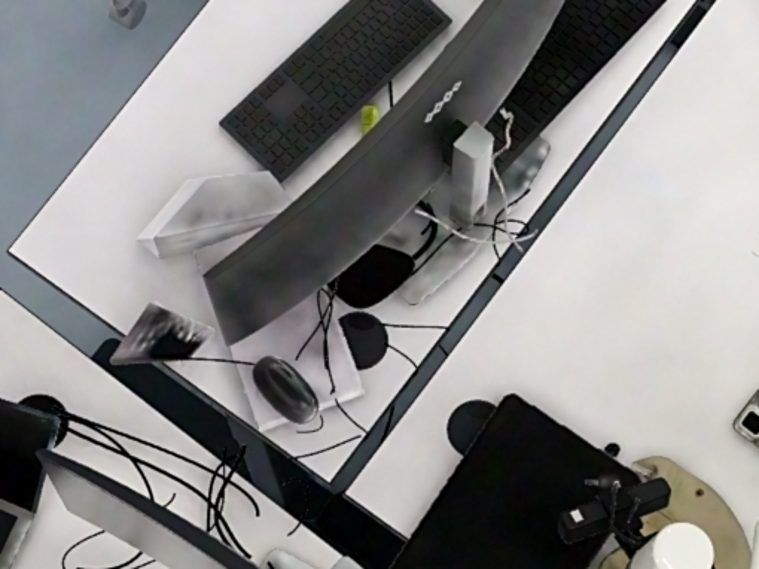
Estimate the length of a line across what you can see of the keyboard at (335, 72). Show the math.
Physical span ≈ 13.8 cm
Edge pixels: (305, 40), (365, 104)
Span in pixels = √((365 − 305)² + (104 − 40)²) = 88 px
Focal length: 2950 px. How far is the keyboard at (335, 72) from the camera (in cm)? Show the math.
Depth = focal length × physical span ÷ span in pixels = 2950 × 13.8 ÷ 88 = 462.6 cm
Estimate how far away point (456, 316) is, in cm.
441.7
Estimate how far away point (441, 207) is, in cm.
444.1
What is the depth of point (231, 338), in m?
4.19
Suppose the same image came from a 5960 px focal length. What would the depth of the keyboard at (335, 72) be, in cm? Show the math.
Depth = focal length × physical span ÷ span in pixels = 5960 × 13.8 ÷ 88 = 934.6 cm
